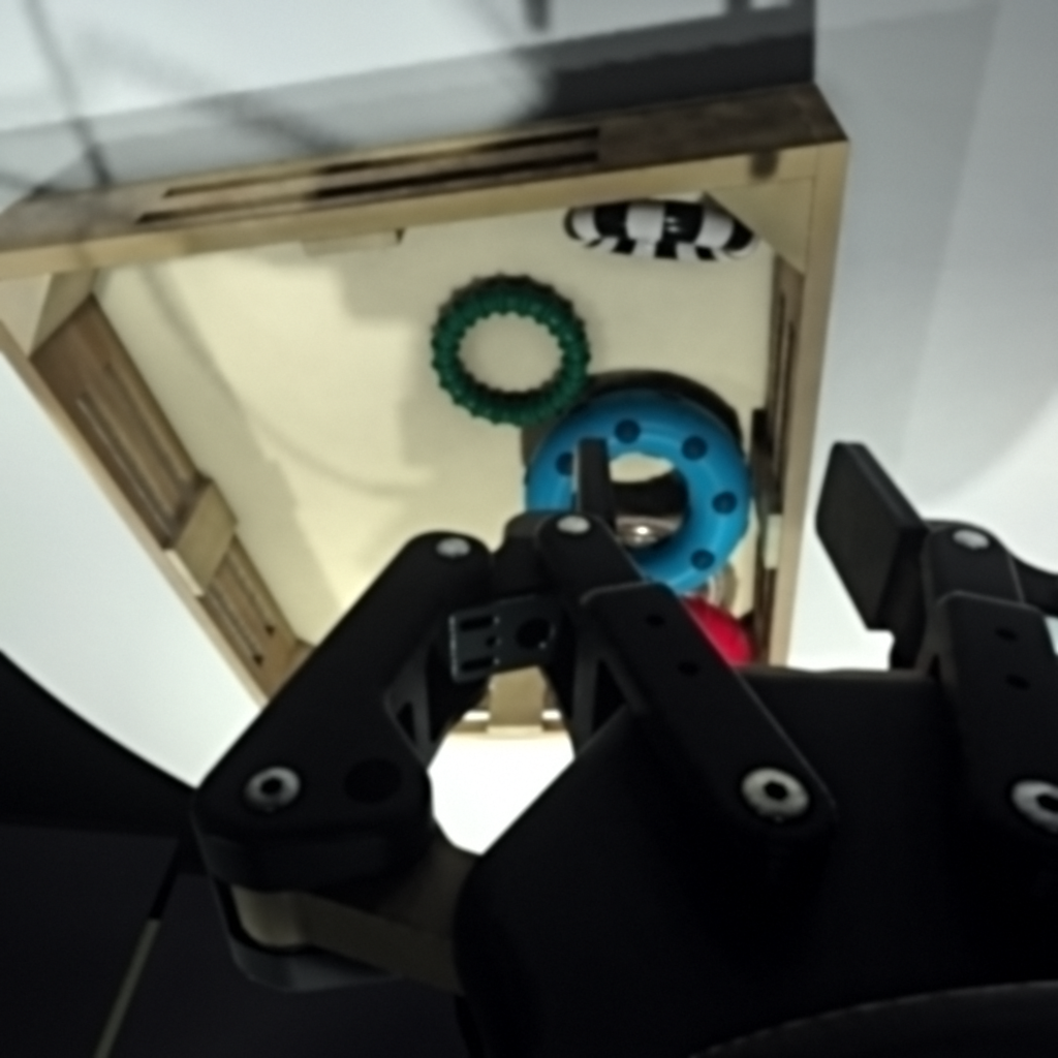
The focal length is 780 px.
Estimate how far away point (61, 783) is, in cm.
172.2
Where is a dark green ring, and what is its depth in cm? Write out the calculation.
Location: (452, 329)
Opposite edges: (432, 349), (589, 362)
Span in pixels = sqrt((589 - 432)**2 + (362 - 349)**2) = 158 px
Real span ~ 6.0 cm
Distance from the camera = focal length * real span / span in pixels = 780 * 6.0 / 158 = 29.6 cm
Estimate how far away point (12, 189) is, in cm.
28.3
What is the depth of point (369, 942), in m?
0.08
